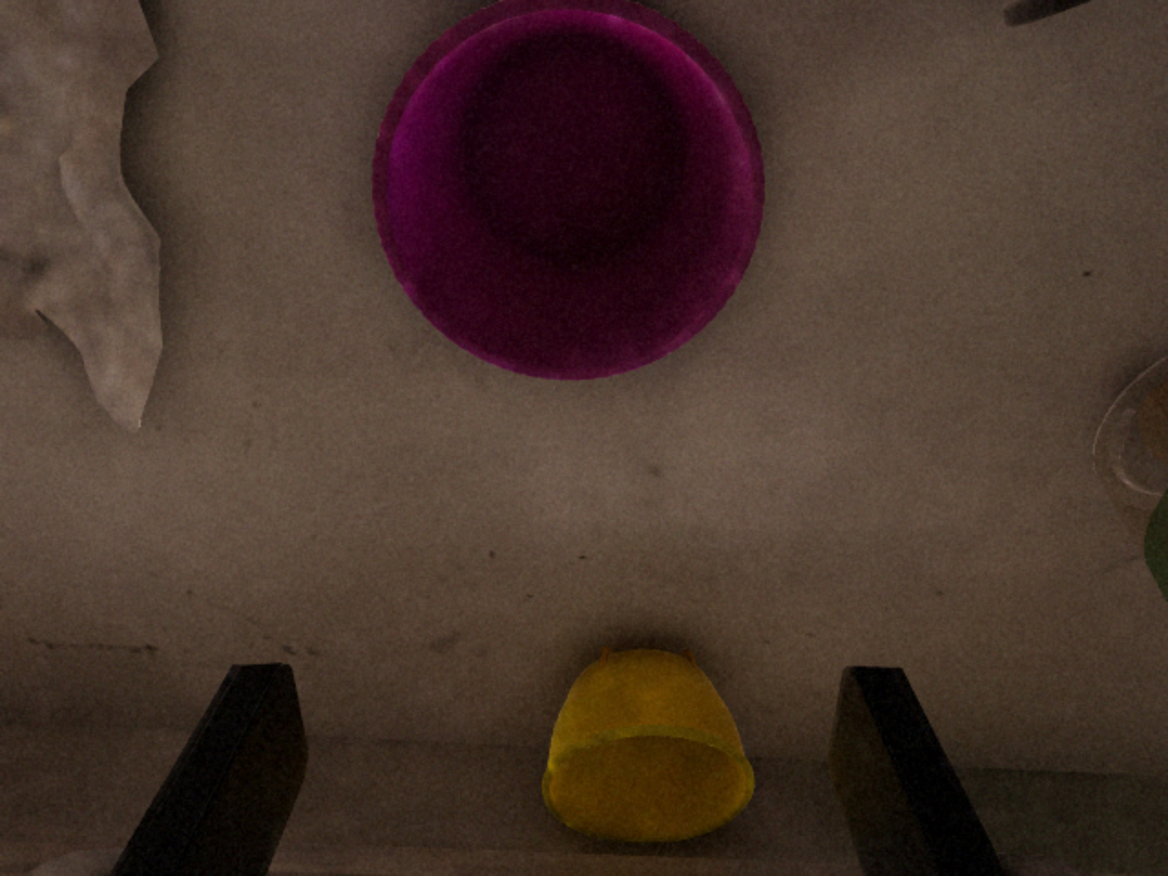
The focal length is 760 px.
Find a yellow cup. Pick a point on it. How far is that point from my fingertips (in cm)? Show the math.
Where the fingertips would meet: pixel (567, 659), depth ≈ 12.1 cm
Yellow cup: pixel (657, 761), depth ≈ 24.5 cm
Ahead = object depth - fingertip depth = 24.5 - 12.1 = 12.4 cm
Right of the fingertips ≈ 2.6 cm
Down from the fingertips ≈ 6.9 cm
Straight-line distance = √(ahead² + right² + down²) = √(12.4² + 2.6² + 6.9²) = 14.4 cm
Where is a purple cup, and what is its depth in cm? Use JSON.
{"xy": [553, 239], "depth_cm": 15.2}
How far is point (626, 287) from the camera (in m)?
0.146
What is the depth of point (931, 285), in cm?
16.2
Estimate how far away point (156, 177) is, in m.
0.148
